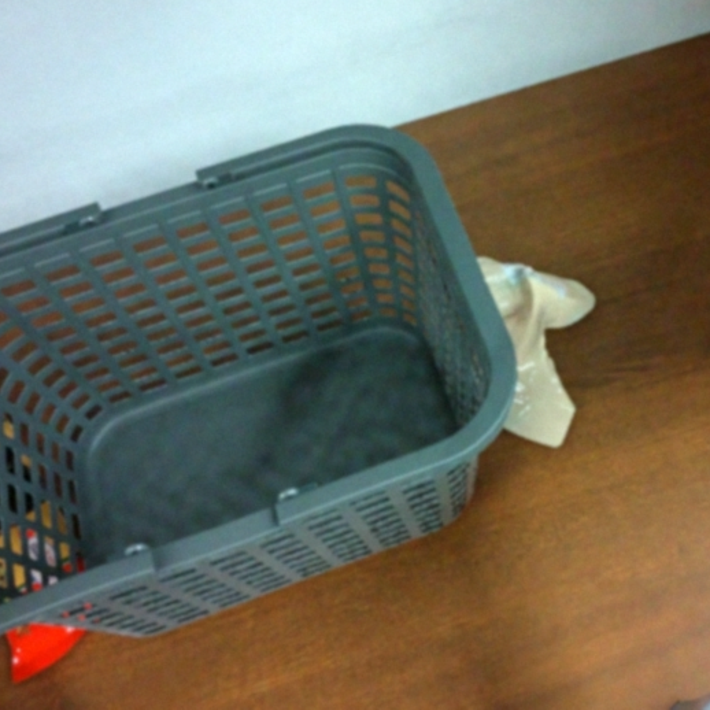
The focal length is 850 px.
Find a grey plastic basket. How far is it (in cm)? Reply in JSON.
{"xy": [156, 539], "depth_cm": 78.7}
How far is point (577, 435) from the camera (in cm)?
83.5
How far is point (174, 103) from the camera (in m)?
0.928
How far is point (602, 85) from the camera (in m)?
1.070
